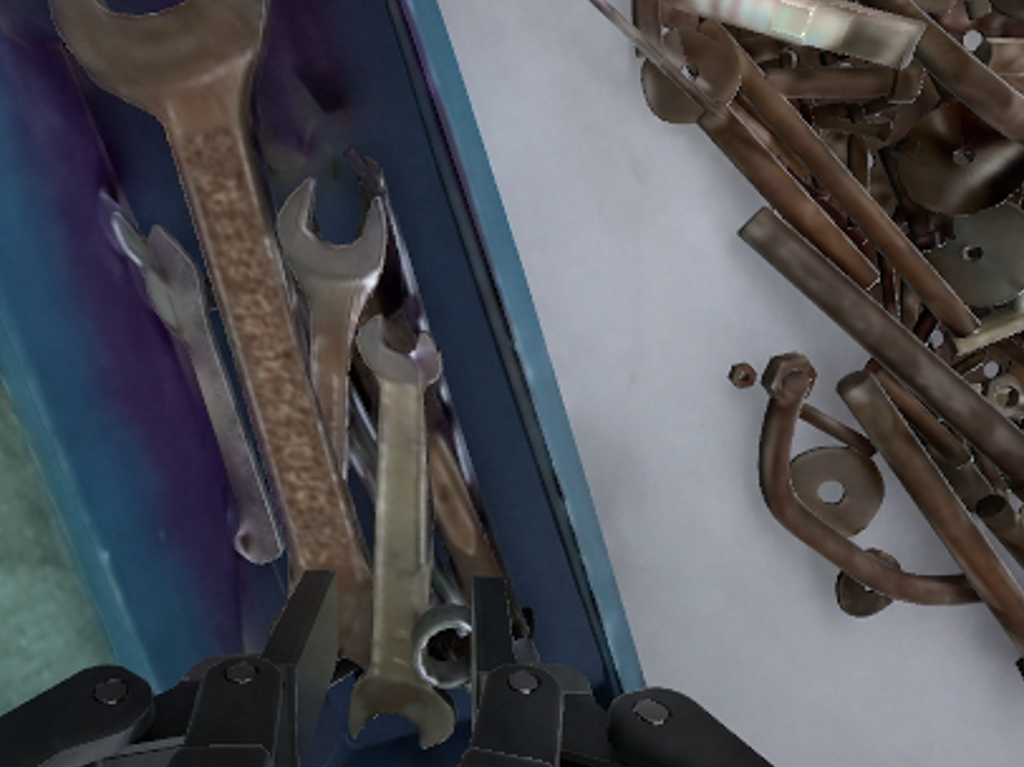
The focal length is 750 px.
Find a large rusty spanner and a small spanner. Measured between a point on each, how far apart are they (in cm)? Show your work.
Large rusty spanner: at (228, 41), depth ≈ 19.0 cm
Small spanner: at (394, 367), depth ≈ 20.0 cm
Gap in the image plane ≈ 9.3 cm
Depth gap = 20.0 - 19.0 = 1.0 cm
Total distance = √(gap in the image plane² + depth gap²) = √(9.3² + 1.0²) = 9.4 cm
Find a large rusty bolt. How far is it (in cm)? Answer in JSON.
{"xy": [906, 460], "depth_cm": 19.3}
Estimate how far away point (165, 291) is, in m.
0.217
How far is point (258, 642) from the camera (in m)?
0.223
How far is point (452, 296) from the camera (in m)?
0.220
